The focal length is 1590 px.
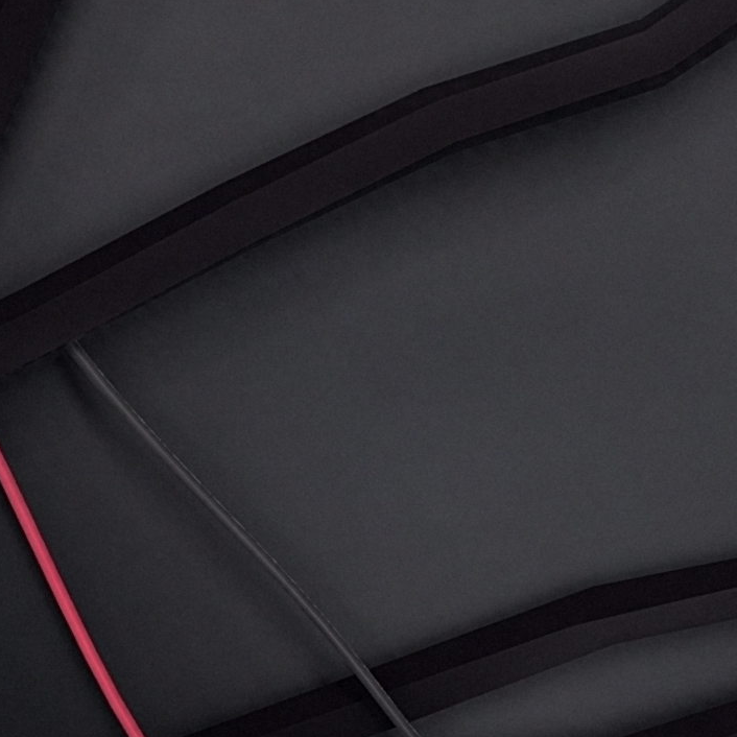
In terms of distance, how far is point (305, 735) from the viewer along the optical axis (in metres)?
0.09

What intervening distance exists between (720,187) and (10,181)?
42 mm

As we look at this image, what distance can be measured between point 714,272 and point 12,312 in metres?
0.04

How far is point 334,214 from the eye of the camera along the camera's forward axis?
0.09 meters

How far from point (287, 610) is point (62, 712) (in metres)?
0.01

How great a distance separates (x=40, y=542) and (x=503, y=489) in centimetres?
2.9

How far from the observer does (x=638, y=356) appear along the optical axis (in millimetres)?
98

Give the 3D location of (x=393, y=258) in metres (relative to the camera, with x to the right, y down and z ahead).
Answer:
(0.001, -0.006, 0.094)

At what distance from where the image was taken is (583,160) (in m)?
0.10

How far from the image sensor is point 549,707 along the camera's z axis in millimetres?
101

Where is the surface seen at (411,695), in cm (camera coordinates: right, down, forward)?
(0.3, 2.0, 9.4)

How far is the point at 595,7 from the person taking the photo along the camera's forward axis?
0.10 m

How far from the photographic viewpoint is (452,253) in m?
0.10

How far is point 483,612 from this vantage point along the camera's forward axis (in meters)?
0.10

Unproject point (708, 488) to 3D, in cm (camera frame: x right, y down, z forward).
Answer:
(2.2, 0.8, 10.0)

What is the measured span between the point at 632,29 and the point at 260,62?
2.1 centimetres

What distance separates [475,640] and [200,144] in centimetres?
3.3

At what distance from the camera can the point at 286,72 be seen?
92 millimetres
